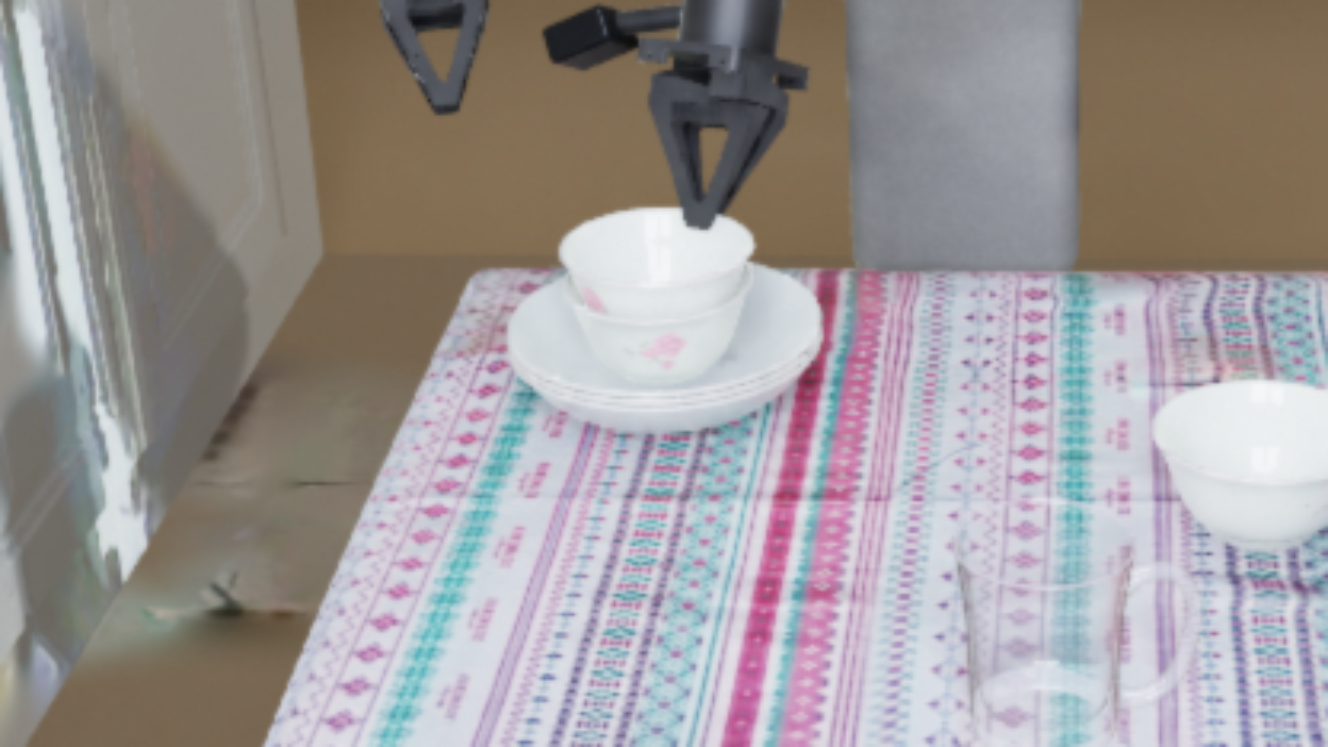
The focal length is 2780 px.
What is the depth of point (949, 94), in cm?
203.3
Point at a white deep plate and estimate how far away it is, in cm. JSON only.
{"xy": [636, 419], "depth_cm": 149.9}
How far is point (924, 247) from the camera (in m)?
2.087
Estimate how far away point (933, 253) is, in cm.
208.8
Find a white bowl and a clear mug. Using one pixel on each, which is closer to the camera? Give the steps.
White bowl: at (675, 272), depth: about 158.6 cm
Clear mug: at (1042, 560), depth: about 124.7 cm
Depths: 124.7 < 158.6
Answer: clear mug
